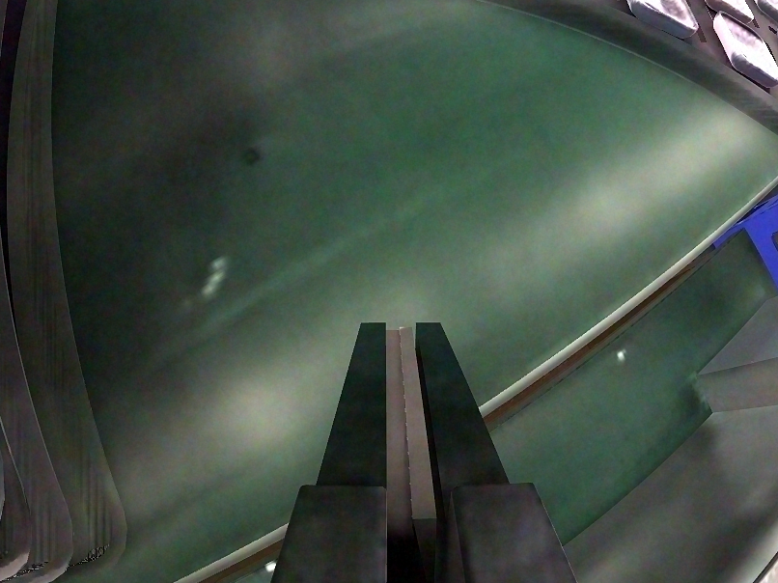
fingertips to the white component at pixel 757,57, forward component along the gripper's pointing direction only (cm)? Digits only. Answer: 13.1
Please estimate how far the point at 606,27 lies ahead of the gripper tips along its pointing axis. Answer in cm. Digits only. Answer: 12.0
Tell me whether the white component at pixel 757,57 is left or right of the end effector. Answer: right
Tell me the sideways offset of the point at 606,27 relative to the end effector. Answer in cm. Answer: 9.2 to the right
Estimate the gripper-frame move that brings the fingertips to the point at 23,103. Answer in cm. Answer: 13.4 to the left, 6.7 up, 7.0 forward
Is the point at 38,141 right of the gripper or left of it? Answer: left
How far vertically does the white component at pixel 757,57 sit from the gripper's forward line, in the gripper's own frame (cm)? Answer: 11.6 up
